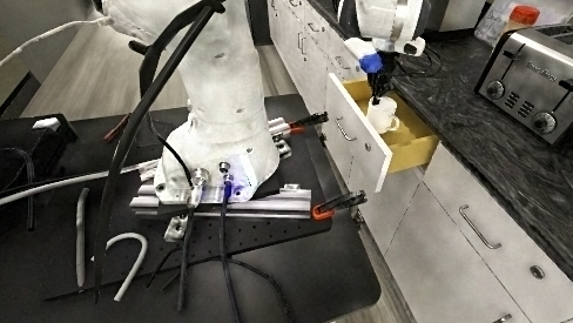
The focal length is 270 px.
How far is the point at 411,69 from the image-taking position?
0.774 m

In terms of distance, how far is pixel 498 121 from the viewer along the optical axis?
0.592 metres

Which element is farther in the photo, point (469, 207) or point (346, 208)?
point (469, 207)

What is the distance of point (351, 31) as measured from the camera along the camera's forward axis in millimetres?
506

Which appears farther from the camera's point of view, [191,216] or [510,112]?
[510,112]

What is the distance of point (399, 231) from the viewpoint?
95.7cm

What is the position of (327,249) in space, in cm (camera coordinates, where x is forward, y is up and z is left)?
(48.1, -15.4, -8.1)

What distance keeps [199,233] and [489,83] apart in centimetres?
76.7

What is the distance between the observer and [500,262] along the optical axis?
53.4 cm

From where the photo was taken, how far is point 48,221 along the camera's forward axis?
577 millimetres

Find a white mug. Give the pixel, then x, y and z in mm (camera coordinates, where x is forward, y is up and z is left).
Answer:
(378, 112), at (702, 139, -268)

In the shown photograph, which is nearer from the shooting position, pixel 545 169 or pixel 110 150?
pixel 545 169

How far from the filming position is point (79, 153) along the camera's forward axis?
2.292 ft

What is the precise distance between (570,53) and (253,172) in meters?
0.688

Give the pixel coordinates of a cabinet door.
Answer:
(452, 295)

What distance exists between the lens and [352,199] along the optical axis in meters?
0.496

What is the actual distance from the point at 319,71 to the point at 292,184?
1.052 metres

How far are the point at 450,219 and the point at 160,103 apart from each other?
7.044ft

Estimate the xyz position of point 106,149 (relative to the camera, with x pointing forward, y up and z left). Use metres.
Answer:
(0.701, 0.033, 0.403)
